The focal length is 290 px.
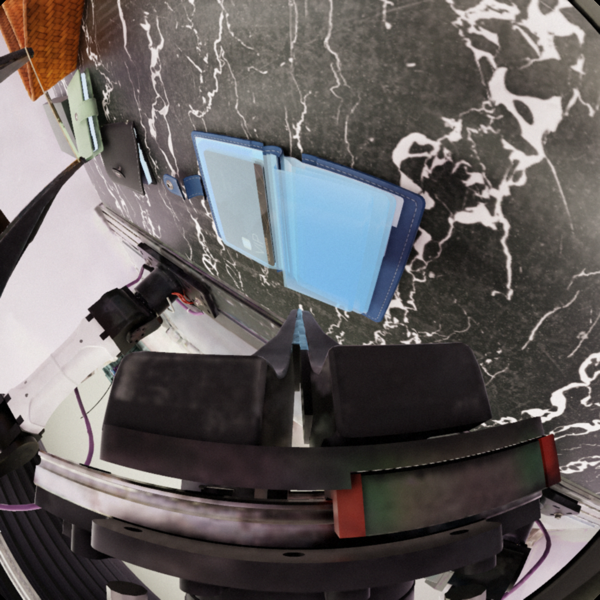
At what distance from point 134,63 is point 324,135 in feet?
0.587

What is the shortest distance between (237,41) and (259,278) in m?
0.199

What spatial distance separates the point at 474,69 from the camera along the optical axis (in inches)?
2.49

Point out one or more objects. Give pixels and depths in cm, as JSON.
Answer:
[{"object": "blue card holder", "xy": [355, 226], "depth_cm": 13.8}, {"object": "grey credit card", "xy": [262, 198], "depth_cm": 16.9}, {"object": "green card holder", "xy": [86, 144], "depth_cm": 22.7}]

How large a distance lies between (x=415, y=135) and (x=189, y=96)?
14.7 cm

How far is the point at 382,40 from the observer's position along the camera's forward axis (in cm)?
7.4

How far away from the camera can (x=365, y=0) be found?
63mm

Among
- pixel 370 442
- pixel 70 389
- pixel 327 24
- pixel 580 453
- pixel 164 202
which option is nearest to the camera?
pixel 370 442

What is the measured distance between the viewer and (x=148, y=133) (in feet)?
0.676

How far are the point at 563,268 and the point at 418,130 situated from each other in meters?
0.086

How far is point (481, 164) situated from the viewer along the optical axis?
88mm

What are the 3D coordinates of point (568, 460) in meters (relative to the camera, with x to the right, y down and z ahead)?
(0.246, 0.147, 0.153)

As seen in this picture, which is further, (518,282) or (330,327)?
(330,327)

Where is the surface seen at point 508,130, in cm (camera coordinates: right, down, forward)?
(7.4, -6.0, 7.1)

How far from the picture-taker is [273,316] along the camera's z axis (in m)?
0.334

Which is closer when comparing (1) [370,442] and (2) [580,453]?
(1) [370,442]

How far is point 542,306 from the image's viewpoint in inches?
4.20

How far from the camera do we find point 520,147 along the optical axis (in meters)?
0.072
